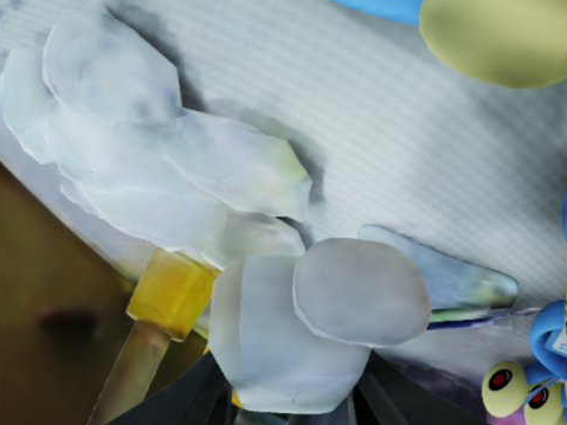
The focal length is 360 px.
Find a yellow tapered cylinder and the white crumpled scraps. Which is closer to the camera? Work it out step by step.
Yellow tapered cylinder: at (168, 298), depth ≈ 27.9 cm
White crumpled scraps: at (139, 130), depth ≈ 14.3 cm
Depths: 14.3 < 27.9
Closer: white crumpled scraps
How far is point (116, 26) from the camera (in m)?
0.12
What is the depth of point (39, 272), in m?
0.33
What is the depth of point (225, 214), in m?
0.20
